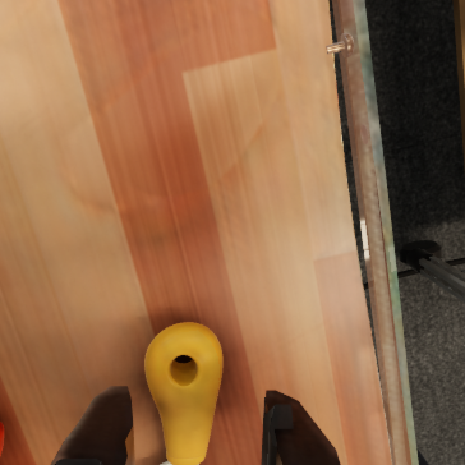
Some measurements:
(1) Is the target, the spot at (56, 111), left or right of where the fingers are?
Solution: Left
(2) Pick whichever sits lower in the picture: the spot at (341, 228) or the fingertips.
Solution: The fingertips
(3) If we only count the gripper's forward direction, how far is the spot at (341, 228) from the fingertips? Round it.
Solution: 2 cm
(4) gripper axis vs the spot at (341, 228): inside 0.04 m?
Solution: No
